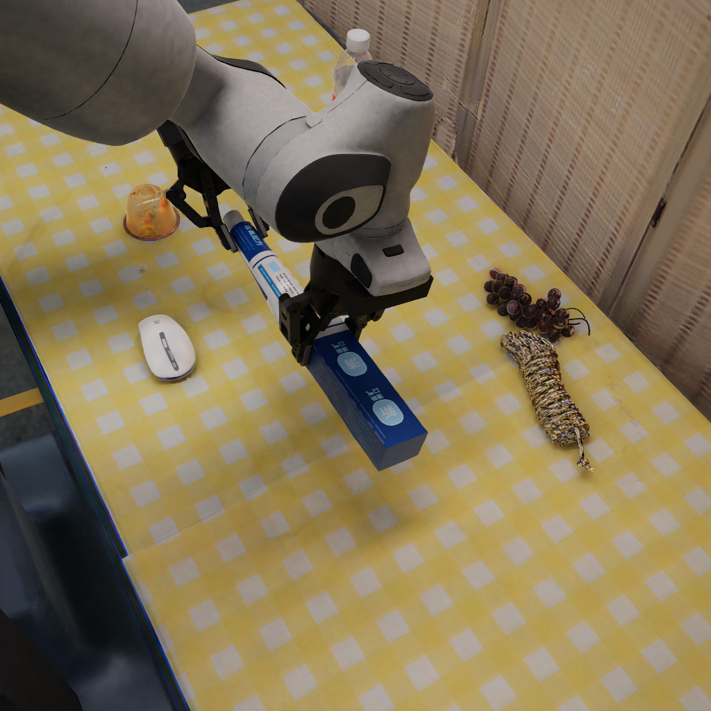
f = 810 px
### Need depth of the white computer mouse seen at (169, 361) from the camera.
100.9 centimetres

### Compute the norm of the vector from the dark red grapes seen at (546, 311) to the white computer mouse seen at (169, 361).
50.3 centimetres

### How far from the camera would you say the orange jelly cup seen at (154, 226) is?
115.6 centimetres

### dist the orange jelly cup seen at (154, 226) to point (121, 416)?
31.1 centimetres

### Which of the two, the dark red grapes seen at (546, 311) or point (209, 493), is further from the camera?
the dark red grapes seen at (546, 311)

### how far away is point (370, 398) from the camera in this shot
84.6 centimetres

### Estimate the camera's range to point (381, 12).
153.1 centimetres

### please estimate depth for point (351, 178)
64.4 centimetres

